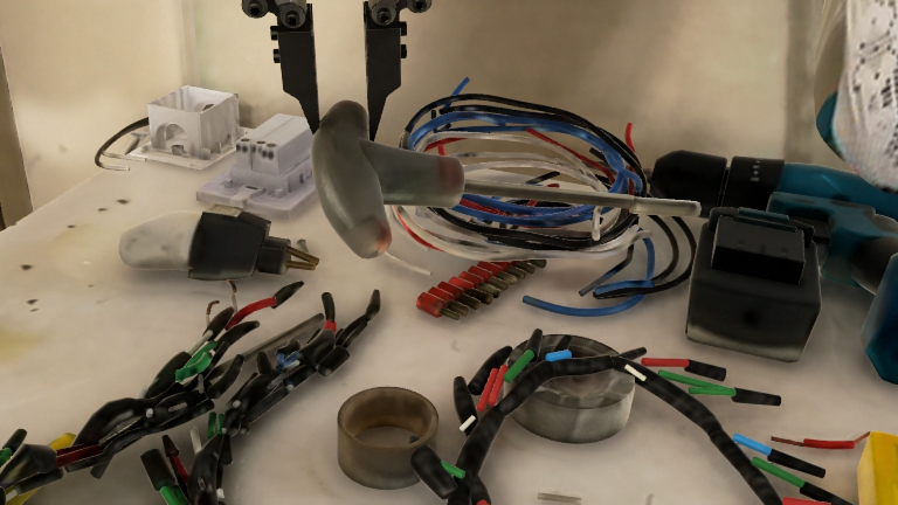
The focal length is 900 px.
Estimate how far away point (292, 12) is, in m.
0.315
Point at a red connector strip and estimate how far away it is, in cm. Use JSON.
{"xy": [444, 299], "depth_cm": 51.7}
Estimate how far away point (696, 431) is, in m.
0.440
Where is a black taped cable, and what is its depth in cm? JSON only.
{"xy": [483, 438], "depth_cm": 39.7}
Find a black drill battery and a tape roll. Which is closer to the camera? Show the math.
Black drill battery: pixel (766, 296), depth ≈ 48.0 cm
Tape roll: pixel (573, 405), depth ≈ 41.8 cm
Depths: 41.8 < 48.0
Closer to the camera: tape roll
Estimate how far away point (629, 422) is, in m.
0.443
